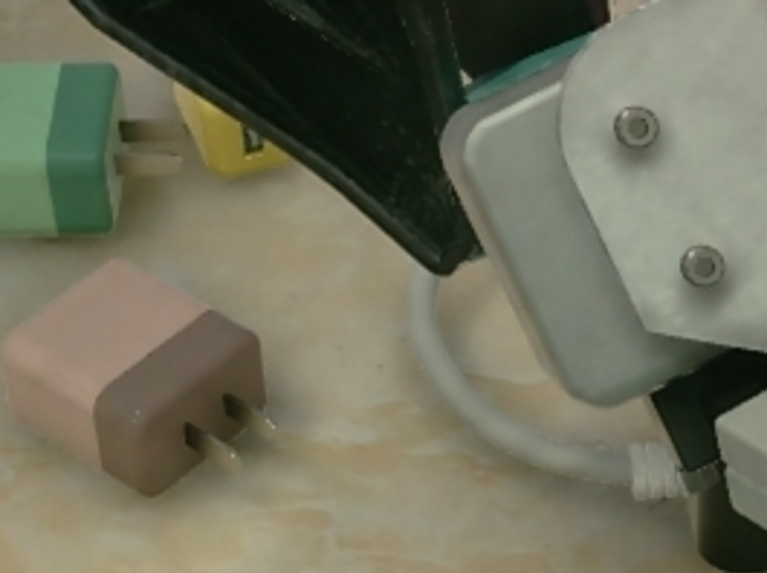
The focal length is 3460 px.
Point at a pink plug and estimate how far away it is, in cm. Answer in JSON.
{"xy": [102, 374], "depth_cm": 76.8}
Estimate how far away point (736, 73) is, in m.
0.435
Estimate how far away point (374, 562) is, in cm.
76.3
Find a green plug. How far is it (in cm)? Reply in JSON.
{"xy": [24, 175], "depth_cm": 82.7}
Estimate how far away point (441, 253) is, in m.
0.597
